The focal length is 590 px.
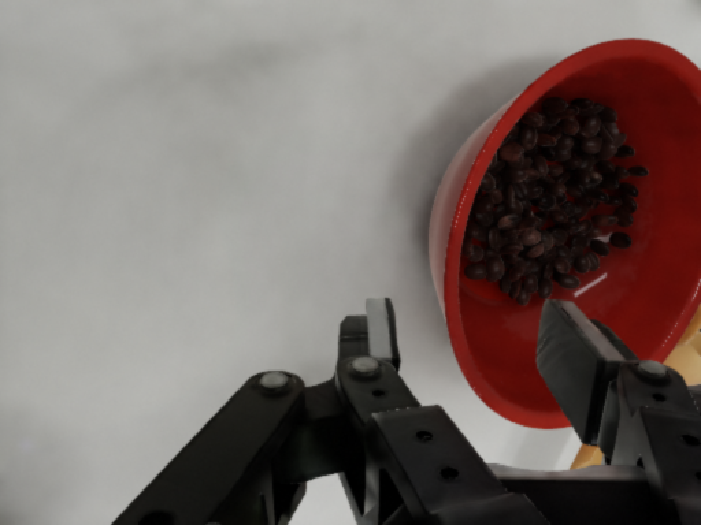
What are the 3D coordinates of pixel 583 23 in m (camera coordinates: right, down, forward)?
(0.109, -0.112, 0.276)

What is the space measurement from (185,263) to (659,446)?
17.4 centimetres

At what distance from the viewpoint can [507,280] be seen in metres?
0.287

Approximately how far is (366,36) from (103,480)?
0.203 m

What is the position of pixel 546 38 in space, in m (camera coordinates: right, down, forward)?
(0.089, -0.102, 0.269)

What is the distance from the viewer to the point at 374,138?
243 millimetres

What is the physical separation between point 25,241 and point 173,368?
72 mm

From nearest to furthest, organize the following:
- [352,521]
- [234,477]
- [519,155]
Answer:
[234,477]
[519,155]
[352,521]

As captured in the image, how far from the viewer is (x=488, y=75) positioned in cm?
26.0

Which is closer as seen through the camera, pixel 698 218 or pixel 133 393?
pixel 133 393

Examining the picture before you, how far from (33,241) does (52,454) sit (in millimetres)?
83

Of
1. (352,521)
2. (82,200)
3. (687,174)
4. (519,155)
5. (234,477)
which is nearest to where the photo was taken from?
(234,477)

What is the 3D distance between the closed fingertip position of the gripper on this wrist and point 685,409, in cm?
6.7

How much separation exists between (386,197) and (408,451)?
0.581ft

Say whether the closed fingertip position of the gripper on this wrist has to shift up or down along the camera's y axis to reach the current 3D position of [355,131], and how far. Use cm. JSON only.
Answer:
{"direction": "up", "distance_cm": 7.2}

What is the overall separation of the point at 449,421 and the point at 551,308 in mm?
72

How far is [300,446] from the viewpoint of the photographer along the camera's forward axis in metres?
0.111

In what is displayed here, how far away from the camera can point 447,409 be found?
30.9 cm

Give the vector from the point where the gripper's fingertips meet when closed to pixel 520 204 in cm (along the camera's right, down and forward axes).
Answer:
(4.6, -4.5, 10.2)

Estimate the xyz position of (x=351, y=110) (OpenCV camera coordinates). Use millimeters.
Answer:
(0, -61, 235)

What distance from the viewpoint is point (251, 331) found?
0.243 meters

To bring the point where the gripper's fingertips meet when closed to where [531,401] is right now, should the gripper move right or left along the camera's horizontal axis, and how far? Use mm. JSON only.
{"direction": "right", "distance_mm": 48}

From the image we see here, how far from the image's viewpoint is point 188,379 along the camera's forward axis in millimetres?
237

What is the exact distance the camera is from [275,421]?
103 millimetres

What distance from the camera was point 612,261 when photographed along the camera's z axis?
30.8cm

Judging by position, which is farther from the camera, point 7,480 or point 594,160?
point 594,160
